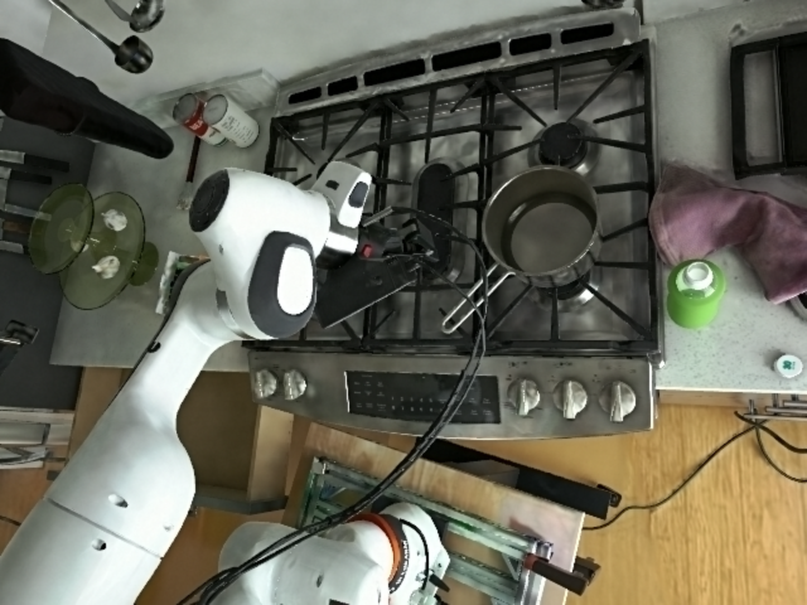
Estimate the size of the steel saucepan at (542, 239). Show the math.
Real size: about 18.4 cm
Edges: (536, 166), (547, 287)
Size in the image = sqrt((547 - 536)^2 + (287 - 166)^2) = 121 px
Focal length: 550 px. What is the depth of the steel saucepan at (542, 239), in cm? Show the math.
Depth = focal length * real size / size in the image = 550 * 18.4 / 121 = 83.6 cm
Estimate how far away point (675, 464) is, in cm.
157.3
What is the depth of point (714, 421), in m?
1.556
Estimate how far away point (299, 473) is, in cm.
123.5
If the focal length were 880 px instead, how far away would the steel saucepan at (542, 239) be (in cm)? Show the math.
Depth = focal length * real size / size in the image = 880 * 18.4 / 121 = 133.8 cm
